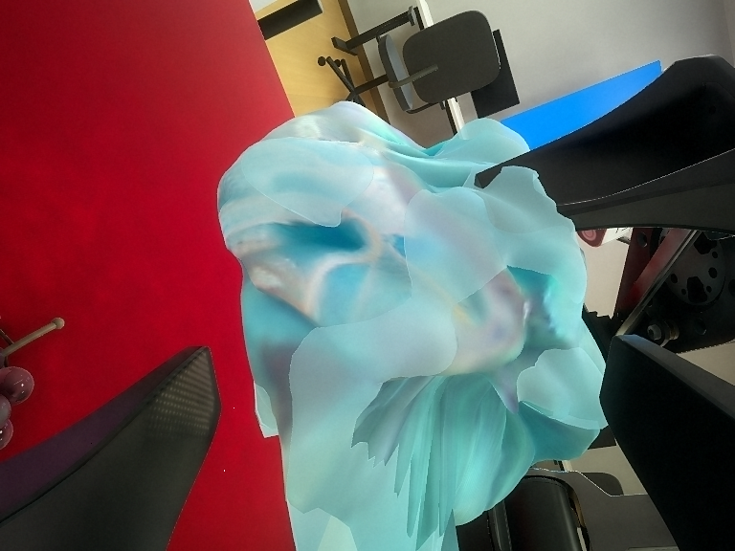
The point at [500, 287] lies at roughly 10.8 cm from the camera.
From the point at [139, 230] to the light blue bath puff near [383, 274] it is 26.8 cm.
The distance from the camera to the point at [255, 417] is 38.5 cm.
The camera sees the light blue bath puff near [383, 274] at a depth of 11.6 cm.
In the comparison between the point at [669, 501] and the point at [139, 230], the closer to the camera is the point at [669, 501].
